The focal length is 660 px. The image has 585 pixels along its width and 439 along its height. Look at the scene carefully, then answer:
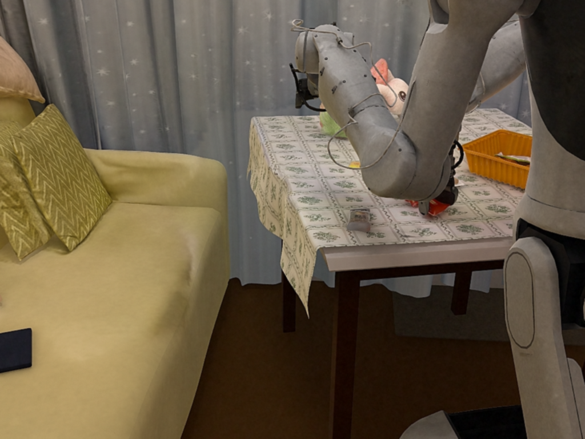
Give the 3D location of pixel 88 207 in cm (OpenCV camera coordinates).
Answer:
(-62.9, -3.6, 203.5)

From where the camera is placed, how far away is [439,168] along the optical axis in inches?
38.84

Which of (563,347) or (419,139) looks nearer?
(419,139)

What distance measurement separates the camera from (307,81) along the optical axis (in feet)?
4.49

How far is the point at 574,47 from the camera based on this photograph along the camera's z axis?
91.2cm

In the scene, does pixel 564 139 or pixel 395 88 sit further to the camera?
pixel 395 88

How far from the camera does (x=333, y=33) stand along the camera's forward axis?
1145mm

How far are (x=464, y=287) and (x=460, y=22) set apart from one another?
5.066 ft

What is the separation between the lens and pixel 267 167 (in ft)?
5.49

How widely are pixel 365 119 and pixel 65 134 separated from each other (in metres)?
1.31

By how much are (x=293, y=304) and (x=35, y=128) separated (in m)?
0.98

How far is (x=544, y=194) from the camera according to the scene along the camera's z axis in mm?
1025

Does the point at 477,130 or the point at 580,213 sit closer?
the point at 580,213

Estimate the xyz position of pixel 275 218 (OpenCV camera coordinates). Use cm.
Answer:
(-4.4, -0.4, 165.7)

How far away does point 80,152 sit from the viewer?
82.76 inches

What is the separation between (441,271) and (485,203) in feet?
0.72

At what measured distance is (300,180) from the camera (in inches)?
61.66

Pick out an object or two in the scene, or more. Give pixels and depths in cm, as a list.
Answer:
- zigzag cushion (76, 214): 197.2 cm
- gray black sesame packet (361, 220): 134.8 cm
